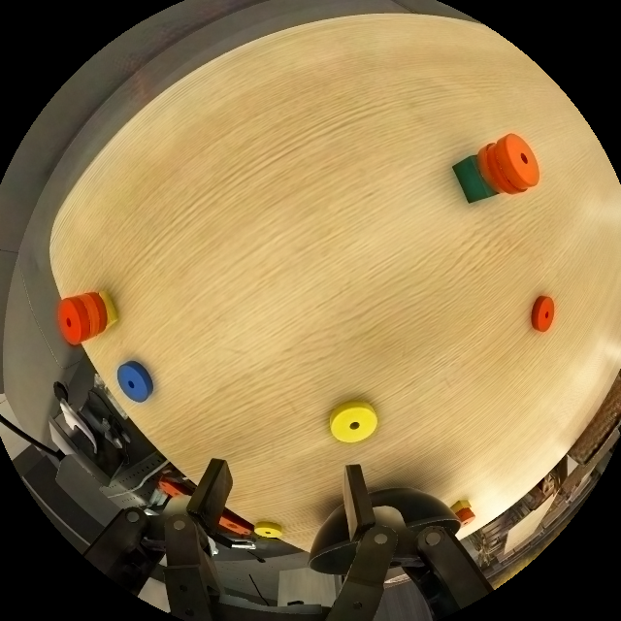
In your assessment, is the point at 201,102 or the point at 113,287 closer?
the point at 201,102

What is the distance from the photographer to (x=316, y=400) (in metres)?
0.163

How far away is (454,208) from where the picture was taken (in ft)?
0.445

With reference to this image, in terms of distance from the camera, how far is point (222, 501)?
0.078 m

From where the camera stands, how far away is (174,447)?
174mm

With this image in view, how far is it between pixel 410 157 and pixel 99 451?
1.950 feet

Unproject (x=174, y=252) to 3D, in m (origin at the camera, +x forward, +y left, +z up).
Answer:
(0.139, 0.096, 0.041)

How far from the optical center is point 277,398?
0.531 feet

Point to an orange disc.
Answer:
[517, 158]

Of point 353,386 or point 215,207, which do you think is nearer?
point 215,207

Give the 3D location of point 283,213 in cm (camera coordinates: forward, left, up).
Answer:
(13.7, 1.7, 6.1)

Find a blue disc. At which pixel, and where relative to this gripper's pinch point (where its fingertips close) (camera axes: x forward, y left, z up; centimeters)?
[140, 387], offset (4.9, 13.0, 1.7)

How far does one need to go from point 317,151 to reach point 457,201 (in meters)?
0.108

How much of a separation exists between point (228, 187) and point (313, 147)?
0.207 ft

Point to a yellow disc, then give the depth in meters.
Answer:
(355, 415), 0.154 meters

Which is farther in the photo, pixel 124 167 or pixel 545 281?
pixel 545 281

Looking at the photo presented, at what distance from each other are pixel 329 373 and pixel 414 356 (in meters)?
0.065

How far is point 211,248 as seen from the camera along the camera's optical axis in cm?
14.0

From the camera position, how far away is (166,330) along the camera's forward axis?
0.150 meters

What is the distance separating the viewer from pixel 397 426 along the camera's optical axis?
170 mm
